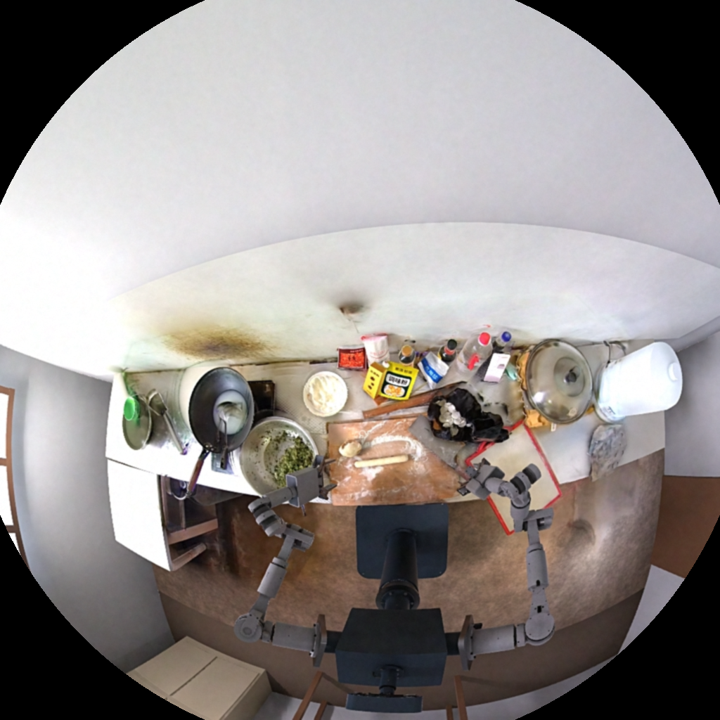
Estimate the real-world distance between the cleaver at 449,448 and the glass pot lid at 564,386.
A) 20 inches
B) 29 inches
A
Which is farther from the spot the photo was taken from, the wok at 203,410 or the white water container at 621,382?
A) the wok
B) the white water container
A
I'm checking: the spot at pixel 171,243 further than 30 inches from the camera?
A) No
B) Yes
A
